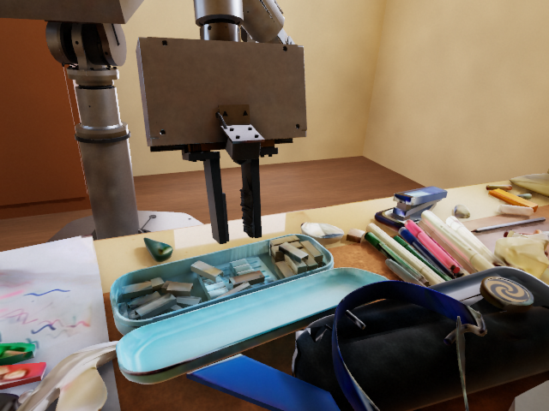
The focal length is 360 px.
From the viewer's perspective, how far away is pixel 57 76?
5.860 ft

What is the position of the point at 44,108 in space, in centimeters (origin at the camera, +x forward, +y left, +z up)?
(181.9, 117.3, 49.6)

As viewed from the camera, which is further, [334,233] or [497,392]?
[334,233]

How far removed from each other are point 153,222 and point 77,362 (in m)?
1.159

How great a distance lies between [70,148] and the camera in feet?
6.370

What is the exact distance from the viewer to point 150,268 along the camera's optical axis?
35.2 cm

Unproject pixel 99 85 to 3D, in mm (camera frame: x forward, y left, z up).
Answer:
(933, 456, 315)

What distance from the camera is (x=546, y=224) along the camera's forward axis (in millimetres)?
532

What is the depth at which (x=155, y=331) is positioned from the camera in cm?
27.9

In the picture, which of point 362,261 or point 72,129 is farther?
point 72,129

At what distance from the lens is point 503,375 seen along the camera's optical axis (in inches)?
9.83

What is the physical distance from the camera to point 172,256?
0.410 metres

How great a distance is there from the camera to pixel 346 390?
194mm

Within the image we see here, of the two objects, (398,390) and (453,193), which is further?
(453,193)

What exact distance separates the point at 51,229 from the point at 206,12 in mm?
1972

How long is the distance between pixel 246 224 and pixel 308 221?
0.171 meters

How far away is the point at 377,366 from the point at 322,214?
1.066ft
